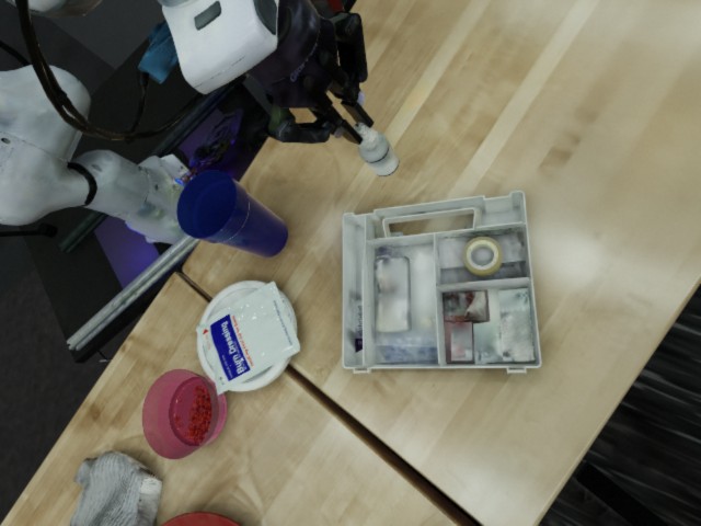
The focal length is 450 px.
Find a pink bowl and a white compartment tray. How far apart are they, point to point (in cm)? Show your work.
Pink bowl: at (157, 421), depth ≈ 64.2 cm
White compartment tray: at (412, 277), depth ≈ 58.5 cm
Gap across the image ≈ 41.3 cm
Depth gap = 64.2 - 58.5 = 5.7 cm
Distance = sqrt(gap across the image^2 + depth gap^2) = sqrt(41.3^2 + 5.7^2) = 41.7 cm
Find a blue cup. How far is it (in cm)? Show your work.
Location: (223, 223)
Edge pixels: (180, 194), (287, 233)
Apparent size = sqrt((287 - 180)^2 + (233 - 194)^2) = 114 px
True size ≈ 15.7 cm
Distance from the camera = focal length * true size / apparent size = 450 * 15.7 / 114 = 62.0 cm
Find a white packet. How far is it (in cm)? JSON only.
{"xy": [234, 356], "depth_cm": 61.4}
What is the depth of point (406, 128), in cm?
63.9
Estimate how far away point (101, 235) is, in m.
1.11
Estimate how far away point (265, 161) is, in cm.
71.3
